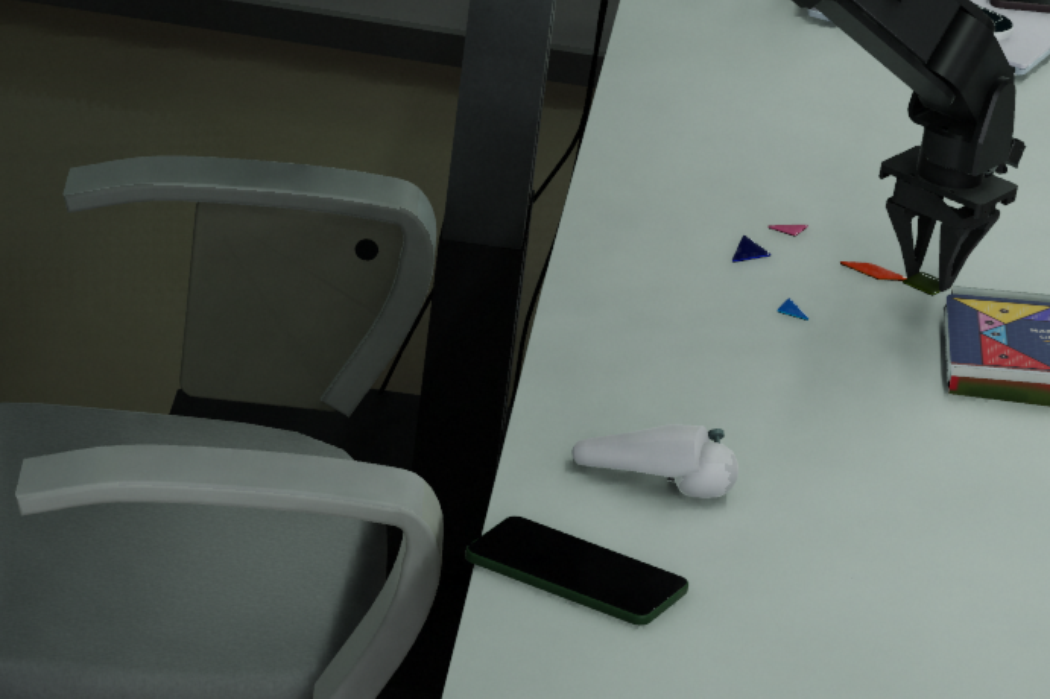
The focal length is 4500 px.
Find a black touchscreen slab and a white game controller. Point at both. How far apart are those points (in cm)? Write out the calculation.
Black touchscreen slab: at (500, 553), depth ≈ 334.9 cm
White game controller: at (692, 449), depth ≈ 346.0 cm
Offset in the image plane ≈ 15.8 cm
Depth offset = 346.0 − 334.9 = 11.1 cm
Straight-line distance = √(offset in the image plane² + depth offset²) = √(15.8² + 11.1²) = 19.3 cm
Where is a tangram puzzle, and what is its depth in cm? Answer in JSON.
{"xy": [1011, 362], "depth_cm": 374.6}
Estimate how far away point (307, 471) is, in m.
3.60
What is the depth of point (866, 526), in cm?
348.9
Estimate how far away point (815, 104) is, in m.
4.26
